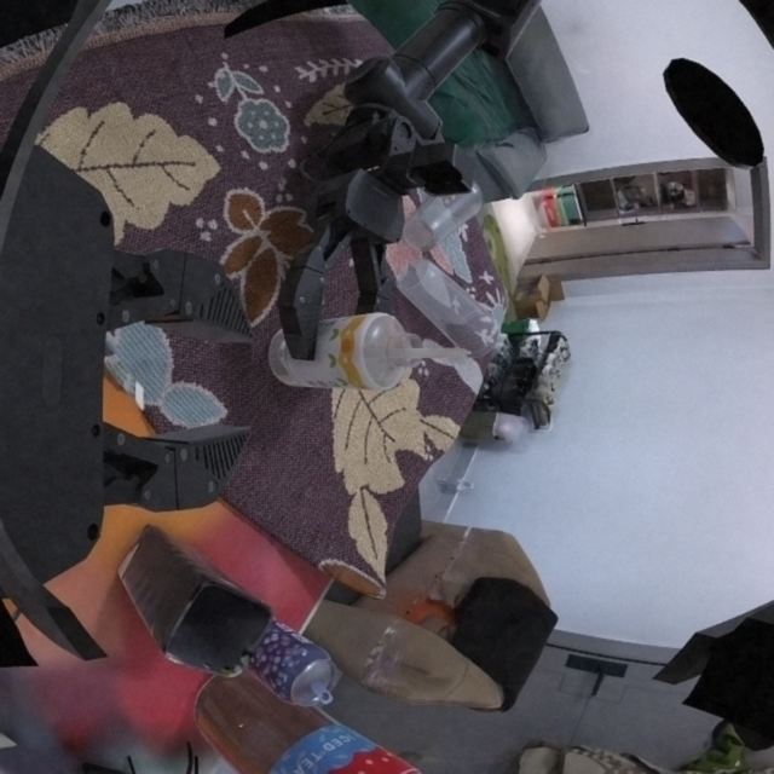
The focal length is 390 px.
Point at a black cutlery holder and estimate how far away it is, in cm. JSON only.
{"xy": [209, 641], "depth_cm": 23.3}
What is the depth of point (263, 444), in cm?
36.4
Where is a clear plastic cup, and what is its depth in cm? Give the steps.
Location: (448, 299)
Edge pixels: (431, 322), (464, 290)
Apparent span = √((464 − 431)² + (322 − 290)²) = 46 px
Physical span ≈ 6.7 cm
Distance from the camera = focal length × physical span / apparent span = 390 × 6.7 / 46 = 56.8 cm
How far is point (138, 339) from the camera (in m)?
0.27
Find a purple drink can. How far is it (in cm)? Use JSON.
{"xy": [312, 680], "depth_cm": 27.2}
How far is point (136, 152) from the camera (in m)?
0.25
